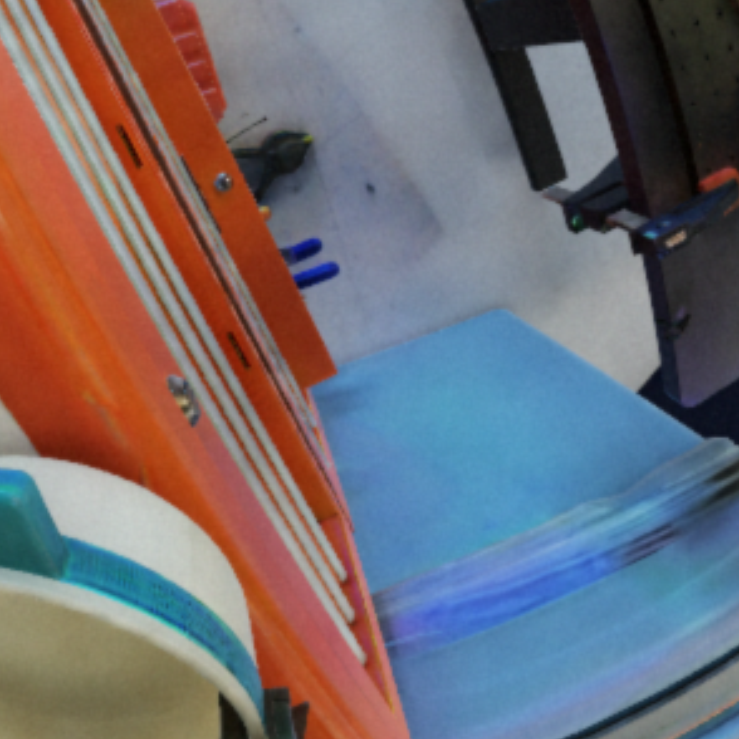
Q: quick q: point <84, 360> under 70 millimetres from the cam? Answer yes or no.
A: no
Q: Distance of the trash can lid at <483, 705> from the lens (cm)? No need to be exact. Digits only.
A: 53
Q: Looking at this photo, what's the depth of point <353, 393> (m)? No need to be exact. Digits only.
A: 1.14
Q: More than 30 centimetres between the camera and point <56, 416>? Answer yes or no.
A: no
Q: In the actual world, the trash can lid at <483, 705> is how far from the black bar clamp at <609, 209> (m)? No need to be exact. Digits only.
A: 0.41
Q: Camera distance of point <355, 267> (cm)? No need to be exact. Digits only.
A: 120
